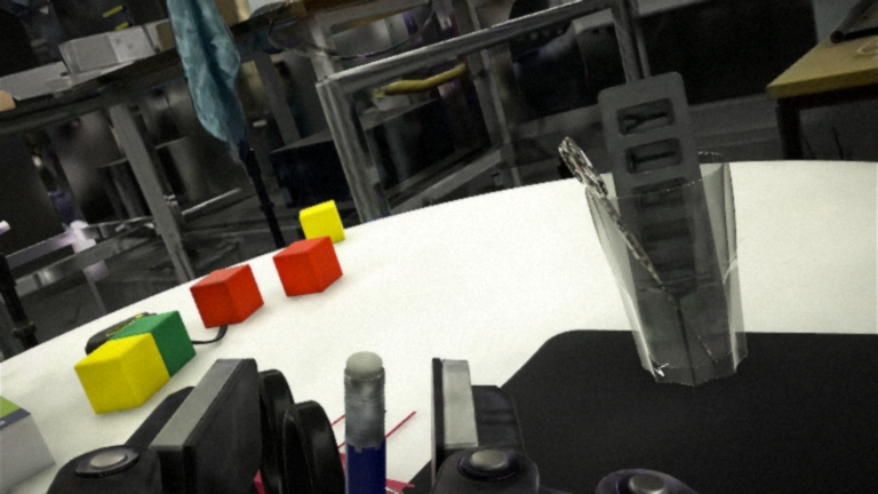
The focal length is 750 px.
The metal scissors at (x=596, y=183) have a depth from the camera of 16 inches.
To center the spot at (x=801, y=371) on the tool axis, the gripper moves 8 inches to the right and 4 inches down.
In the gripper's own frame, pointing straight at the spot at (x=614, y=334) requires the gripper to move down.
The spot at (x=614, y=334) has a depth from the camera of 20 inches.
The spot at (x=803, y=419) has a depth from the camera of 15 inches.
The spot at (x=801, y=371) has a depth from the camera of 16 inches.
